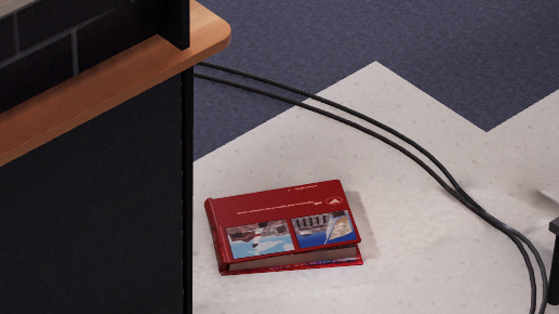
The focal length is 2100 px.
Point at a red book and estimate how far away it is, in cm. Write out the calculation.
Position in the image: (320, 237)
Opposite edges: (213, 241), (354, 221)
Size in the image = sqrt((354 - 213)^2 + (241 - 221)^2) = 142 px
True size: about 16.6 cm
Depth = focal length * true size / size in the image = 2100 * 16.6 / 142 = 245.5 cm
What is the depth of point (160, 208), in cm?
191.8
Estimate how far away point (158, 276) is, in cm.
197.2
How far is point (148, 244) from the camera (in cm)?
193.4
